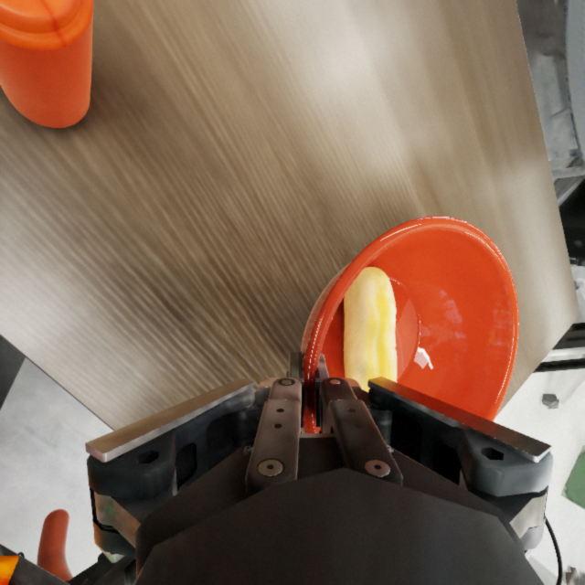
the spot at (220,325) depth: 237 mm
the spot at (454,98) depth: 294 mm
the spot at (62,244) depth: 188 mm
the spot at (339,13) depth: 234 mm
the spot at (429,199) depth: 302 mm
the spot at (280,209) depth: 241 mm
